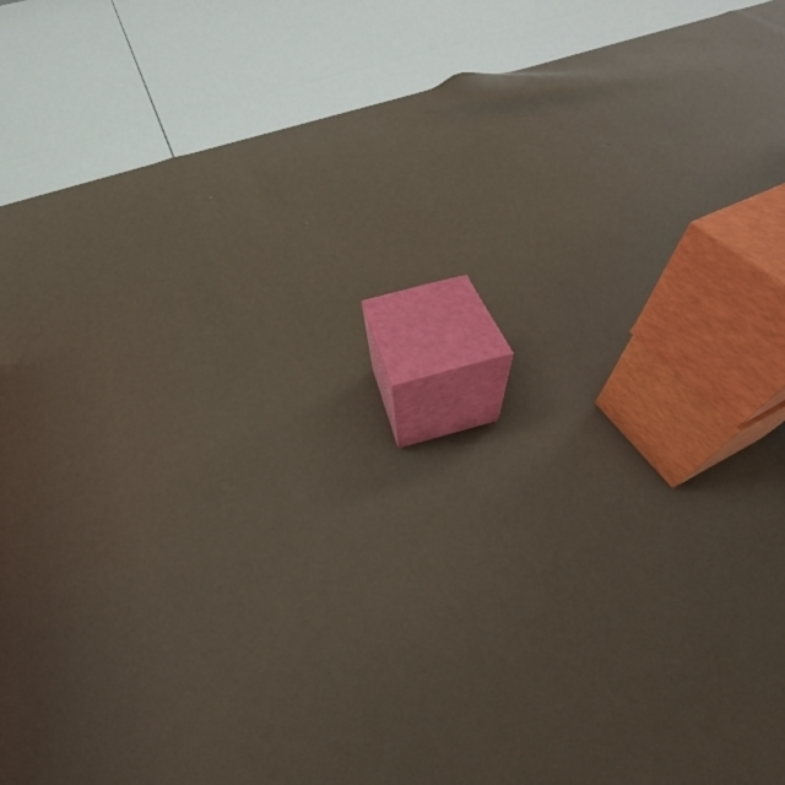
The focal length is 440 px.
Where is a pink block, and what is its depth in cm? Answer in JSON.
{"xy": [448, 336], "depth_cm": 22.2}
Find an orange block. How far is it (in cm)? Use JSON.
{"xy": [688, 437], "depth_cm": 21.1}
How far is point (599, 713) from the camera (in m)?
0.184
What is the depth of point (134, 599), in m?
0.220
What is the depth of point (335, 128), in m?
0.479
